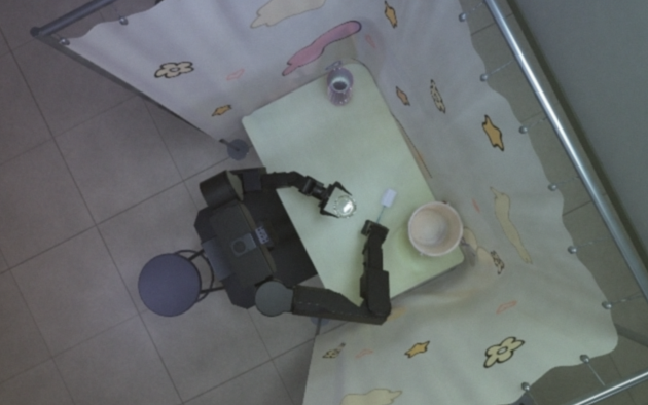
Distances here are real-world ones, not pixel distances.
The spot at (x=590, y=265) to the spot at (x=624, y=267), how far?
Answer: 20 cm
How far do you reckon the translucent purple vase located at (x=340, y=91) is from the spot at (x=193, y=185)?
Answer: 134 cm
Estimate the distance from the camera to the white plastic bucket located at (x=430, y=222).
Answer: 197 cm
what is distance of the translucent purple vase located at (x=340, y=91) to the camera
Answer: 179 cm
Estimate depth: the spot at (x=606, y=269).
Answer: 268 cm
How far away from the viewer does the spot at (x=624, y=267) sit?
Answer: 267 cm
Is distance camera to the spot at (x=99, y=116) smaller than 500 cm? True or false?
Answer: true
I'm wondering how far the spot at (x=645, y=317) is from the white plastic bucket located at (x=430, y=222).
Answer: 169 cm
